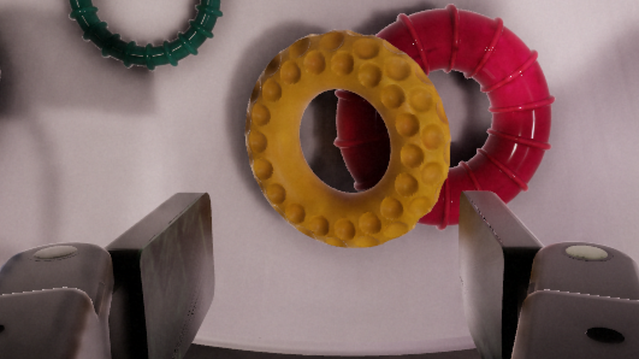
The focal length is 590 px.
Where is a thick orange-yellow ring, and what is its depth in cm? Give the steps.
Pixel: (344, 213)
Edge pixels: (270, 60), (424, 214)
Apparent size = √((424 - 270)² + (214 - 60)²) = 218 px
Real size ≈ 8.7 cm
Depth = focal length × real size / apparent size = 590 × 8.7 / 218 = 23.5 cm
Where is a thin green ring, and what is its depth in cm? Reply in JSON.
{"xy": [117, 49], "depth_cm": 24.0}
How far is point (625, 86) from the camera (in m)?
0.27
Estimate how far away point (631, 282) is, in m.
0.06
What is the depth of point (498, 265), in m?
0.08
